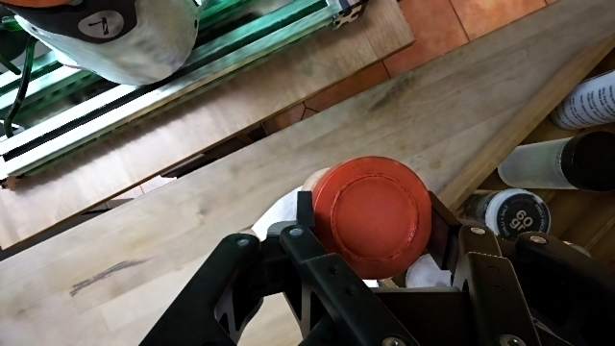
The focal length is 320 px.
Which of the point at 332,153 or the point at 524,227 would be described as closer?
the point at 524,227

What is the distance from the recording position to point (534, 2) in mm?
1330

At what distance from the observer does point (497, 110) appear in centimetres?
38.4

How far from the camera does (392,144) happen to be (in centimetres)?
38.0

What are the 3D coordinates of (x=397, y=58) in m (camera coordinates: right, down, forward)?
(0.365, -0.467, 1.312)

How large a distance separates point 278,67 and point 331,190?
0.332 metres

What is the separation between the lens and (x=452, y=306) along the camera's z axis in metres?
0.087

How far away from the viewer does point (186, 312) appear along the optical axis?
0.266ft

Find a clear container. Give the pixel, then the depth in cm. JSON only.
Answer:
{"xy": [516, 169], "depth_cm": 33.7}

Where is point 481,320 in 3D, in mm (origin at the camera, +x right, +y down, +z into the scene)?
(40, 34, 75)

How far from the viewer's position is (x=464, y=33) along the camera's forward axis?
1.321 m

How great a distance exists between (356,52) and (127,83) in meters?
0.286

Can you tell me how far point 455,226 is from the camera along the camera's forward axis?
0.422 feet

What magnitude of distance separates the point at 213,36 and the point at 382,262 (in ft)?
1.303

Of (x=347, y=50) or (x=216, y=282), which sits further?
(x=347, y=50)

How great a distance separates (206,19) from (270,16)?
9.2 cm

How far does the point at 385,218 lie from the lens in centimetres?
14.3

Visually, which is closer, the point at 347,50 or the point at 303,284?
the point at 303,284
